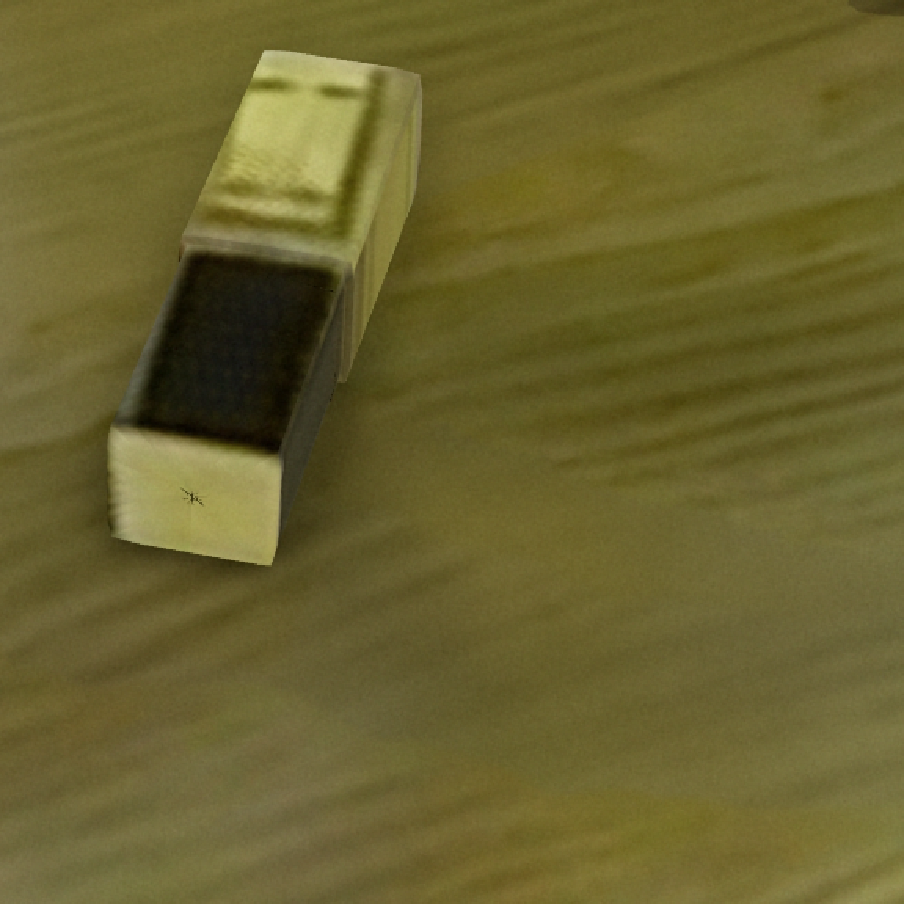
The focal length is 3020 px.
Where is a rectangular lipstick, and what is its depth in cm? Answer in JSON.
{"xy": [209, 485], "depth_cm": 34.5}
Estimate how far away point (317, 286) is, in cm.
35.7
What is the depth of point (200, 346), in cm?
35.0
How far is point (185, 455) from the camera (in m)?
0.34
